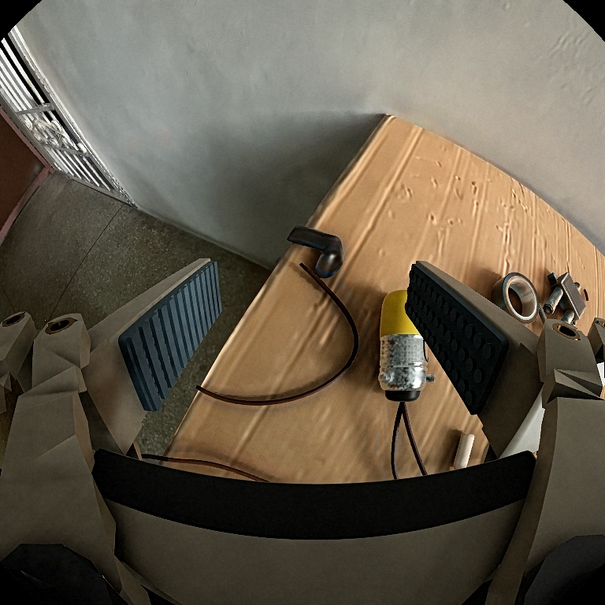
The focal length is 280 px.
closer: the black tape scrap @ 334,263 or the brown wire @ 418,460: the brown wire
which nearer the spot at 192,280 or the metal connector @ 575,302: the spot at 192,280
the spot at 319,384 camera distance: 17 cm
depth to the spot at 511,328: 4 cm
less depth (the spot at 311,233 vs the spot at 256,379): the spot at 256,379
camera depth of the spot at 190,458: 15 cm
